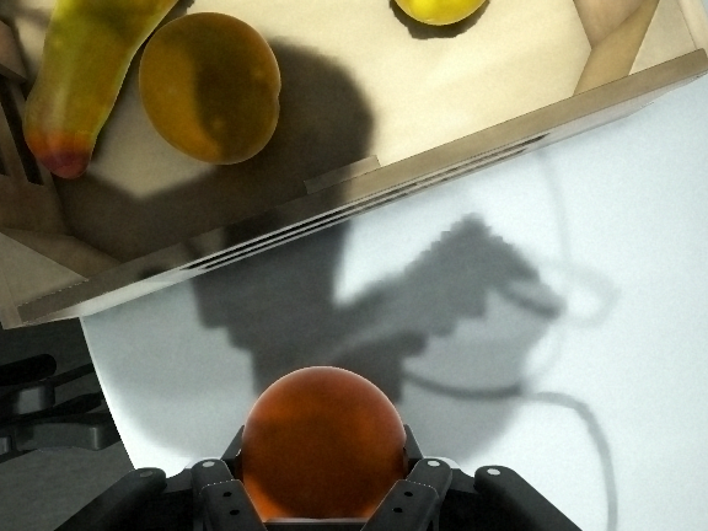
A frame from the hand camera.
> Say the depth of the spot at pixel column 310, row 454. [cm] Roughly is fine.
13 cm
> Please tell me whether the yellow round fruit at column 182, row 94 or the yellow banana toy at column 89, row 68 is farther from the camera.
the yellow banana toy
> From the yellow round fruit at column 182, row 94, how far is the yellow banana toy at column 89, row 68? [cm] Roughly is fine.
6 cm
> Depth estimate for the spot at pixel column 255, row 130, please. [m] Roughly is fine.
0.16 m
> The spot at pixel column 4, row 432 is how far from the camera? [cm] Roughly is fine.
24 cm
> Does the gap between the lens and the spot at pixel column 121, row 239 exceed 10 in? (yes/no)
no
